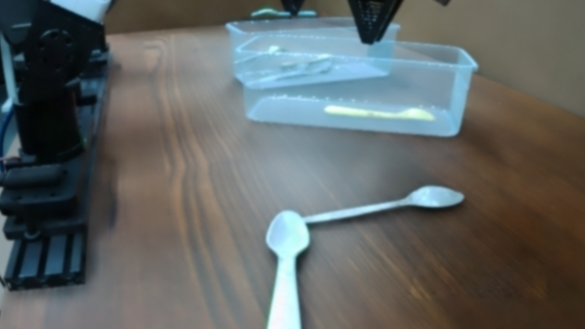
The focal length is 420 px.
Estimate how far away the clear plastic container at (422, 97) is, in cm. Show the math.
True size ~ 29.1 cm
Opposite edges: (242, 75), (467, 92)
Size in the image = sqrt((467 - 242)**2 + (92 - 75)**2) = 226 px
Distance = focal length * true size / size in the image = 420 * 29.1 / 226 = 54.1 cm
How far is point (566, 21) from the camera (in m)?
0.606
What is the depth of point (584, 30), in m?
0.575
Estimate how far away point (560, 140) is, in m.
0.515
